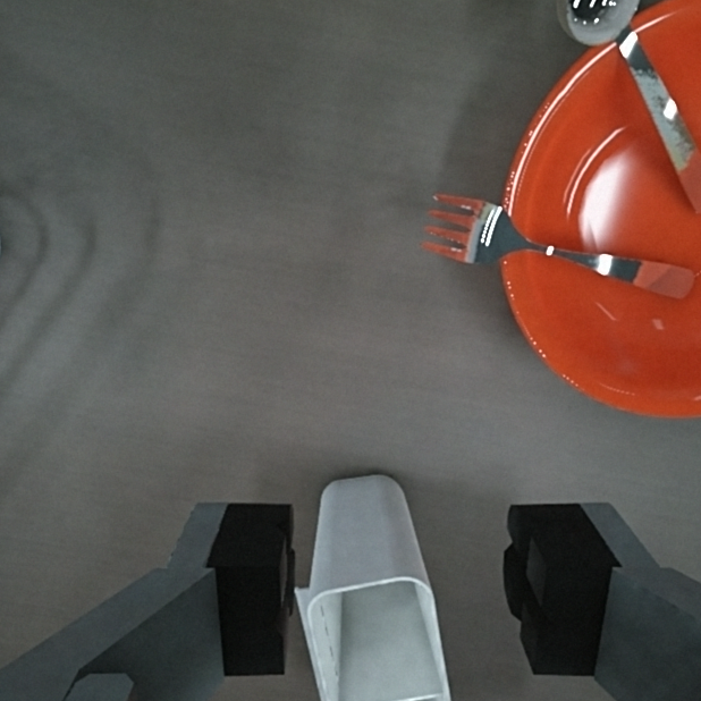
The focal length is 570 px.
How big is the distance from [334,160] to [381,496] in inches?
6.85

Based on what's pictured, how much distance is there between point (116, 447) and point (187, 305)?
97mm

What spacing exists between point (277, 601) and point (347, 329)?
23.8cm

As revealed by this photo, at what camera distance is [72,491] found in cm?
34.0

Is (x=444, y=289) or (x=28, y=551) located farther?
(x=28, y=551)

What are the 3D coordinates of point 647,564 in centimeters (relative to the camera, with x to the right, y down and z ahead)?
(3.7, 2.7, 7.3)

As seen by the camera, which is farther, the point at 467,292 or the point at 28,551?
the point at 28,551

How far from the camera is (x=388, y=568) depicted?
24.6 centimetres

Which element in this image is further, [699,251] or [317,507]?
[317,507]

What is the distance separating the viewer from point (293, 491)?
13.31 inches

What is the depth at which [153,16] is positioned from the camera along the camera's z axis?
265 millimetres

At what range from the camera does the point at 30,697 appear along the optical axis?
5.3 centimetres

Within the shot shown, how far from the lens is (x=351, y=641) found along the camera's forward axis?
12.14 inches

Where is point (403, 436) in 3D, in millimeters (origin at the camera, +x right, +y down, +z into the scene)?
(30, 49, 327)

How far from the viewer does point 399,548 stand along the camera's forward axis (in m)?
0.259

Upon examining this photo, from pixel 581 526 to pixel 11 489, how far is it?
1.161 feet

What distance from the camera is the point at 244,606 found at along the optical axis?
0.074 meters

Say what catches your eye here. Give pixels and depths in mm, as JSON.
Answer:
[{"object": "white cutlery holder", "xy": [351, 619], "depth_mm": 323}, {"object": "silver utensil", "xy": [496, 228], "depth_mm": 232}]
